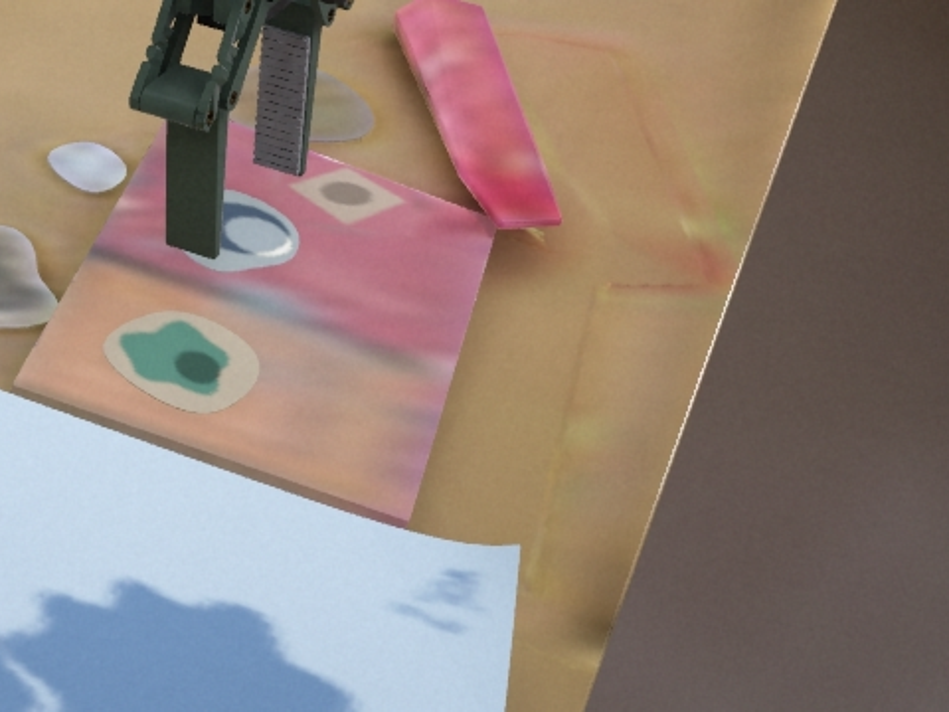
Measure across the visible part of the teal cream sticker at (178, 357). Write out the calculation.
Real size: about 5.9 cm
Edge pixels: (118, 327), (246, 391)
Size in pixels = sqrt((246 - 118)^2 + (391 - 327)^2) = 143 px
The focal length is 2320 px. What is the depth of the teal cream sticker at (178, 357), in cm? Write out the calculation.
Depth = focal length * real size / size in pixels = 2320 * 5.9 / 143 = 95.7 cm
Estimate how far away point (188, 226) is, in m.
0.956
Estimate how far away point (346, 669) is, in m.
0.808
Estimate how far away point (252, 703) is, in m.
0.782
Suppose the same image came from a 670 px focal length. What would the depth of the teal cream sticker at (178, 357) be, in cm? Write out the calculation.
Depth = focal length * real size / size in pixels = 670 * 5.9 / 143 = 27.6 cm
